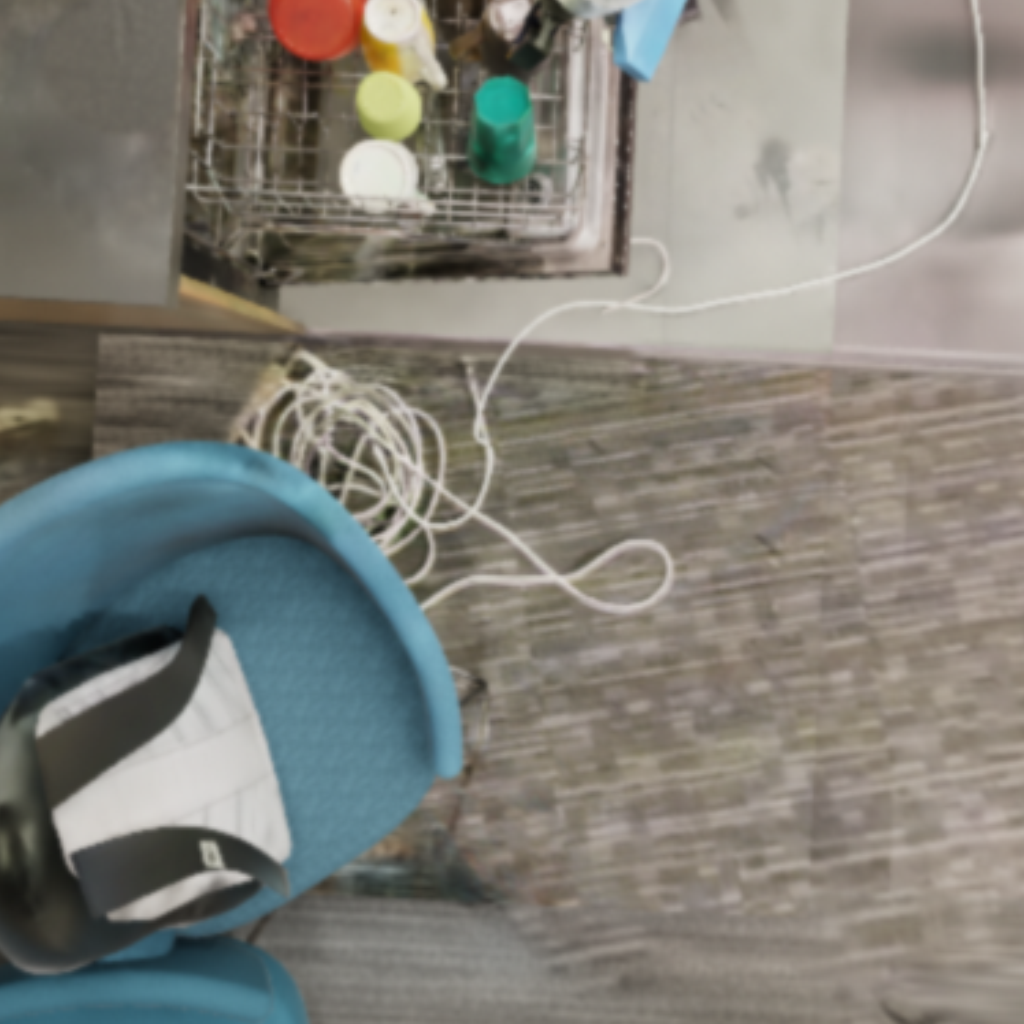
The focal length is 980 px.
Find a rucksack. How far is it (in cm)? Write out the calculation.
Position in the image: (119, 784)
Endpoints: (63, 660), (154, 930)
Apparent size = √((154 - 63)² + (930 - 660)²) = 285 px
True size ≈ 32.6 cm
Depth = focal length · true size / apparent size = 980 · 32.6 / 285 = 112.1 cm
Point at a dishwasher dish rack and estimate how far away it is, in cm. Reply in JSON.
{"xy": [236, 17], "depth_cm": 119.8}
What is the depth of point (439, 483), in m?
1.784
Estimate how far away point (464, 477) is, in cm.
179.2
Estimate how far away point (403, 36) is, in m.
1.080
